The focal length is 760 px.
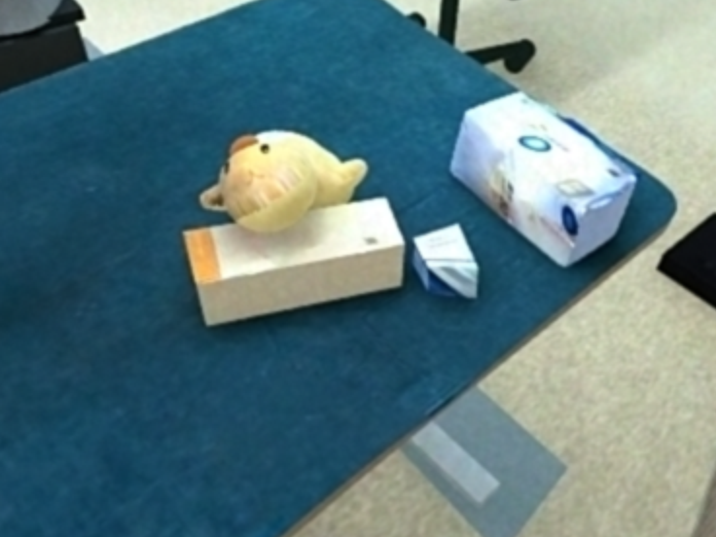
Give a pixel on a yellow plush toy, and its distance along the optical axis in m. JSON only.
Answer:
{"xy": [265, 197], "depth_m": 0.751}

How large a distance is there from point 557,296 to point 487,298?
3.20 inches

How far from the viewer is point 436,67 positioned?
1.128 metres

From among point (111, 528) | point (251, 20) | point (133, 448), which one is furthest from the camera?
point (251, 20)

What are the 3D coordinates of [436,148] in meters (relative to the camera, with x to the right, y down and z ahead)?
(0.107, -0.159, 1.007)

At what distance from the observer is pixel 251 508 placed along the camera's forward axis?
27.11 inches

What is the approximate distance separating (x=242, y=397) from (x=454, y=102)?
0.537 metres

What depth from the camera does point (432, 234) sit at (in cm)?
84.3

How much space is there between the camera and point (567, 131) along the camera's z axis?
0.873 m

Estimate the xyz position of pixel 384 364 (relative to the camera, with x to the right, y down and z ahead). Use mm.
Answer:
(30, 98, 785)

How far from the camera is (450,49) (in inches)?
45.65

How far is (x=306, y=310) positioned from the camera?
831 mm

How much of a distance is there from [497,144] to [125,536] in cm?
54.2

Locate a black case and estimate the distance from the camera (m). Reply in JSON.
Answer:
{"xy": [709, 248], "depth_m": 1.785}

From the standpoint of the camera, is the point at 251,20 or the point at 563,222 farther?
the point at 251,20

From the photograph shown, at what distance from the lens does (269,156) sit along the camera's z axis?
2.520ft

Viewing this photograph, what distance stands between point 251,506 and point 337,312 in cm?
22.5

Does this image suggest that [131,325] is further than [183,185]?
No

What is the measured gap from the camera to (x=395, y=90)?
1088mm
